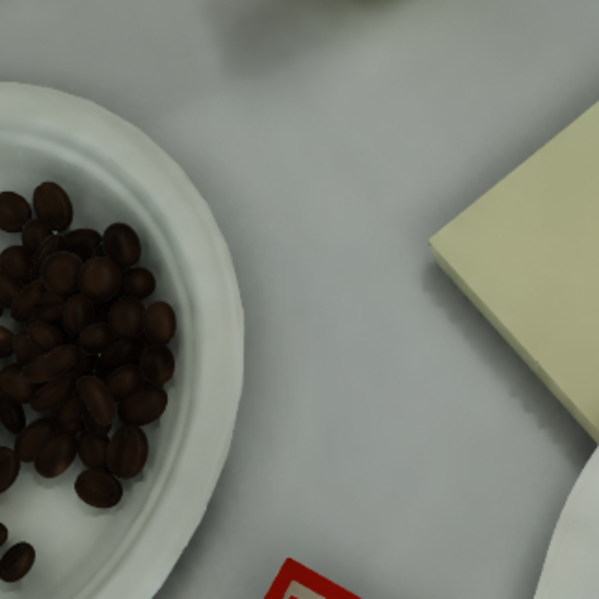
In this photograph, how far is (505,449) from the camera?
330 mm

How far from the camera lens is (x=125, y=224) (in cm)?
36.2

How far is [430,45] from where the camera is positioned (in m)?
0.37

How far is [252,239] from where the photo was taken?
36.5 centimetres

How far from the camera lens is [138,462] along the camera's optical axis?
34.5 centimetres

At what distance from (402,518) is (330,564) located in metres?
0.02

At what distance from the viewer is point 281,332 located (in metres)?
0.35

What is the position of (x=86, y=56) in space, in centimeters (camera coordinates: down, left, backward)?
(-6.0, 5.2, -39.5)

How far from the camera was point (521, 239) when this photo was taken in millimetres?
332

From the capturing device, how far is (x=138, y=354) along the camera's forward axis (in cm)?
35.5

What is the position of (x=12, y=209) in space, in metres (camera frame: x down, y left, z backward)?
(-0.021, 0.067, -0.379)

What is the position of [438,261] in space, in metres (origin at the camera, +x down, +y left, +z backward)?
(-0.008, -0.030, -0.347)

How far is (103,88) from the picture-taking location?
391mm
